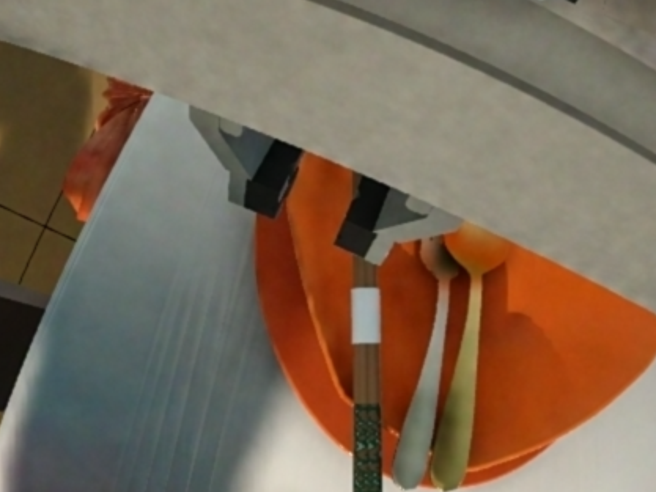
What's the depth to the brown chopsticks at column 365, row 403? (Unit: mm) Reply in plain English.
Measured from the camera, the brown chopsticks at column 365, row 403 are 233 millimeters away.
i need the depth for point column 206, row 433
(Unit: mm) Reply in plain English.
Seen from the camera, point column 206, row 433 lies at a depth of 315 millimeters.
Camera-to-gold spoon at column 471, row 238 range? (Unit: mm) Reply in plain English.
The distance between the lens and the gold spoon at column 471, row 238 is 311 millimeters.
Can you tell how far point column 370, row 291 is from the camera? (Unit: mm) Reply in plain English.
From the viewpoint of this photo, point column 370, row 291 is 243 millimeters away.
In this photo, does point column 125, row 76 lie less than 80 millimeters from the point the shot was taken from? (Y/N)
N
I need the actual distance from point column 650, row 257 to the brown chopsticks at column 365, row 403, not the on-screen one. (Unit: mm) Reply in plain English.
The distance from point column 650, row 257 to the brown chopsticks at column 365, row 403 is 152 millimeters.
